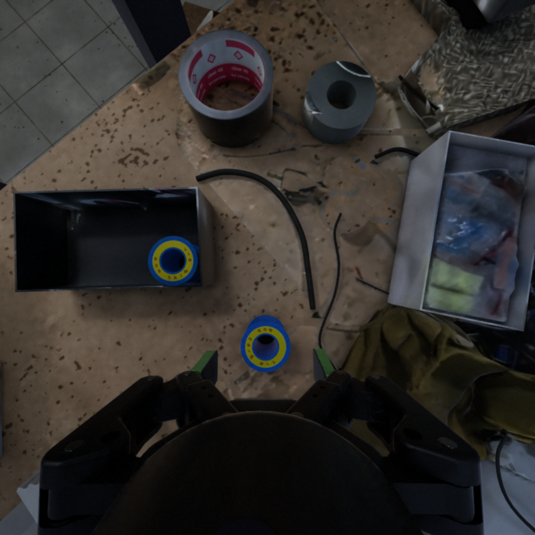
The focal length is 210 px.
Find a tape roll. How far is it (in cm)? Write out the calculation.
Position in the image: (237, 49)
Edge pixels: (180, 88), (273, 88)
Size in the image = 273 - 180 = 93 px
Physical size ≈ 9.6 cm
Depth = focal length × physical size / size in the image = 210 × 9.6 / 93 = 21.7 cm
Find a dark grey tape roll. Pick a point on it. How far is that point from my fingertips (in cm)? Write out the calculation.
Where the fingertips would meet: pixel (265, 361), depth ≈ 17.8 cm
Dark grey tape roll: pixel (336, 75), depth ≈ 24.1 cm
Ahead = object depth - fingertip depth = 24.1 - 17.8 = 6.3 cm
Right of the fingertips ≈ 8.1 cm
Down from the fingertips ≈ -29.9 cm
Straight-line distance = √(ahead² + right² + down²) = √(6.3² + 8.1² + (-29.9)²) = 31.6 cm
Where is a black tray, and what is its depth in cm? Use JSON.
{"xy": [106, 223], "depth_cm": 25.8}
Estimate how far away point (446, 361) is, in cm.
20.1
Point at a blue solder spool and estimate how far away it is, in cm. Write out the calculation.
Position in the image: (268, 362)
Edge pixels: (241, 355), (286, 333)
Size in the image = √((286 - 241)² + (355 - 333)²) = 50 px
Physical size ≈ 5.0 cm
Depth = focal length × physical size / size in the image = 210 × 5.0 / 50 = 21.0 cm
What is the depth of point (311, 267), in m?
0.261
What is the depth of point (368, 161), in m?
0.267
